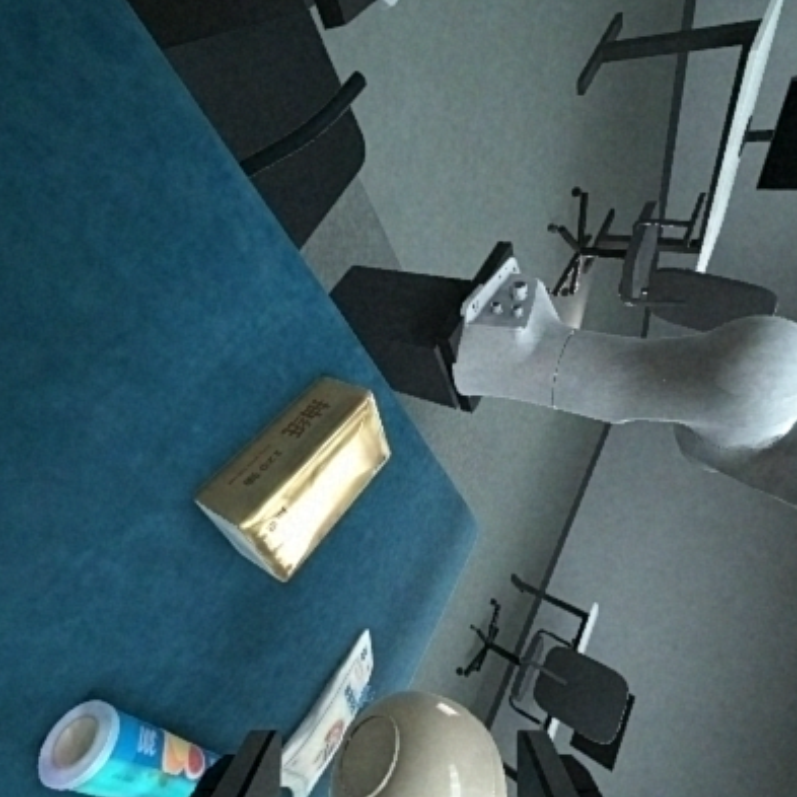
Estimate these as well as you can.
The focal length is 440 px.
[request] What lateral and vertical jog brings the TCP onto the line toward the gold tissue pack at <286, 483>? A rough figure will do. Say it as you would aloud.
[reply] left by four inches / up by two inches
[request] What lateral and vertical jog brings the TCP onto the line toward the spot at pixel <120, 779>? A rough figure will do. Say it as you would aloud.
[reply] left by eight inches / down by six inches
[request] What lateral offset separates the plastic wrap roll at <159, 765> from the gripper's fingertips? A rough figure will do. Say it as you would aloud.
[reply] left by eight inches
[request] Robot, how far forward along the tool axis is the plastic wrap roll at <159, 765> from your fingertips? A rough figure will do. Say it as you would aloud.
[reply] nine inches
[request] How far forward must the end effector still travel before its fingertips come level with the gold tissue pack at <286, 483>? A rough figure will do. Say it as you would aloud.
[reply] nine inches
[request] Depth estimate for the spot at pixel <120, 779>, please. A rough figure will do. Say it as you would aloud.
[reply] twelve inches
